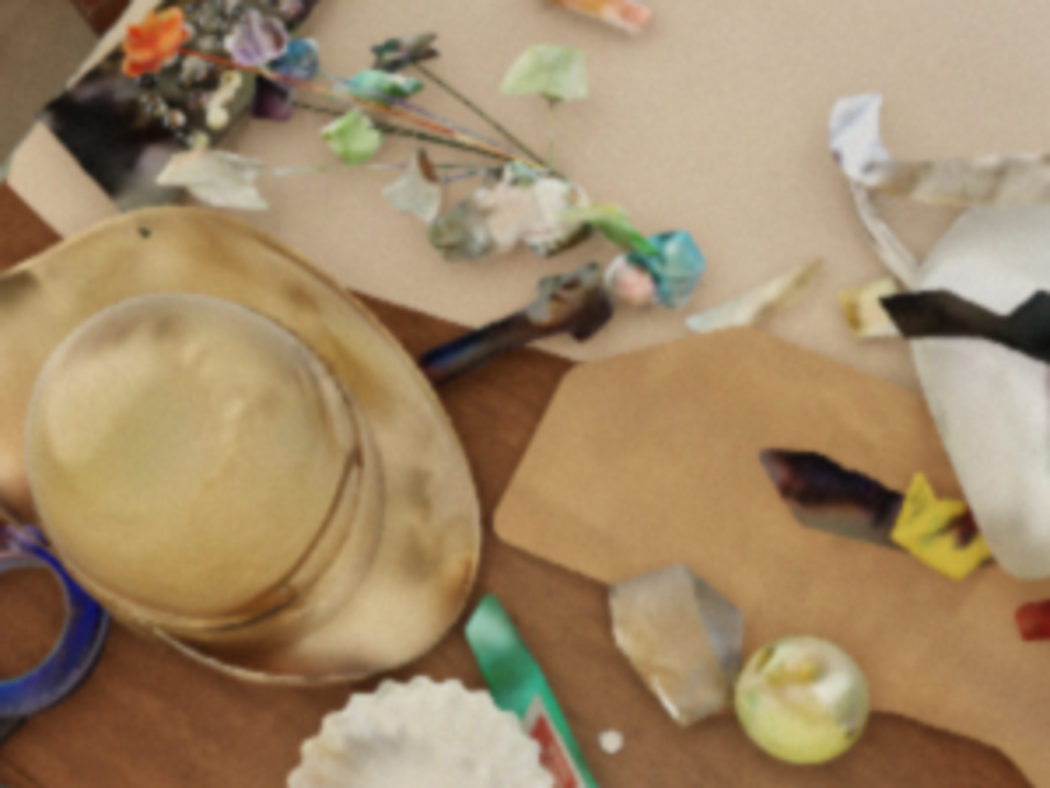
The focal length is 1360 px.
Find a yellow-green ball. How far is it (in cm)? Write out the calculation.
Pixel: (785, 698)
Edge pixels: (735, 700), (868, 700)
Apparent span = 868 - 735 = 133 px
Real span ~ 6.4 cm
Distance from the camera = focal length * real span / apparent span = 1360 * 6.4 / 133 = 65.4 cm
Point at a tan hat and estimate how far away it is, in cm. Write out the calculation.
Pixel: (309, 555)
Edge pixels: (87, 595), (349, 293)
Apparent span = sqrt((349 - 87)**2 + (595 - 293)**2) = 400 px
Real span ~ 22.8 cm
Distance from the camera = focal length * real span / apparent span = 1360 * 22.8 / 400 = 77.5 cm
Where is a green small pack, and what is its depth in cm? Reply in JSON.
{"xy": [516, 684], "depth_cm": 74.6}
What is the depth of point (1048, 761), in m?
0.67
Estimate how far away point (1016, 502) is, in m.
0.64
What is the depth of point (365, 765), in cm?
74.6
